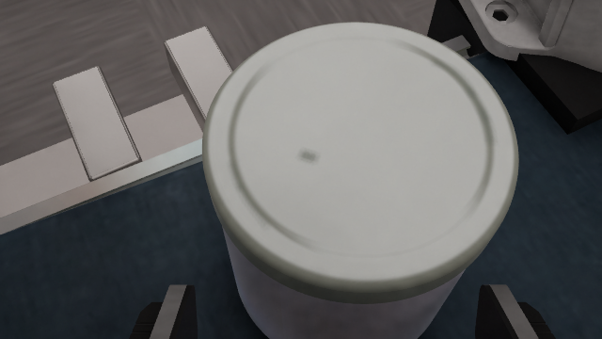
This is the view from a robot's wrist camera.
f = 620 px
Need depth of the point at (41,147) from the camera. Use mm. Answer in a sentence.
The picture puts the point at (41,147) at a depth of 1176 millimetres.

What's the distance to the point at (210,40) from the camera position, in mm? Answer in a sentence.
Looking through the camera, the point at (210,40) is about 384 millimetres away.

Which has more distance from the camera: the point at (493,15) or the point at (371,208)? Answer in a sentence.
In this photo, of the point at (371,208) and the point at (493,15), the more distant one is the point at (493,15).

Give me the depth of the point at (308,157). Use mm. Answer in a sentence.
In this image, the depth of the point at (308,157) is roughly 184 millimetres.

How much is the distance from the point at (442,152) to the point at (41,147), in mm? Answer in a sentence.
The 3D distance between the point at (442,152) and the point at (41,147) comes to 1124 millimetres.

Depth to the point at (323,330), please. Use mm. Answer in a sentence.
The picture puts the point at (323,330) at a depth of 209 millimetres.

How far is it from the point at (308,157) over to the point at (371,208), in mm? Answer in a sentence.
The point at (371,208) lies at a distance from the point at (308,157) of about 24 millimetres.

From where this photo was taken, how far away is the point at (442,152), in mm? Answer in a sentence.
From where the picture was taken, the point at (442,152) is about 185 millimetres away.

